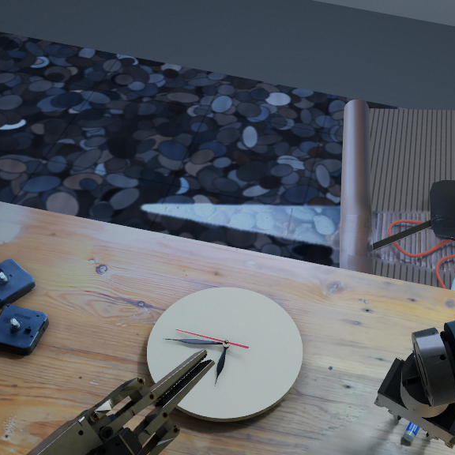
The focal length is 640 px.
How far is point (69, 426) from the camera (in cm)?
56.0
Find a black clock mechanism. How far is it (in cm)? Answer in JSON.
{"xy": [13, 335], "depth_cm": 83.4}
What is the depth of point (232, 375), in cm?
82.2
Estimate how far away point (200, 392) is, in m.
0.800
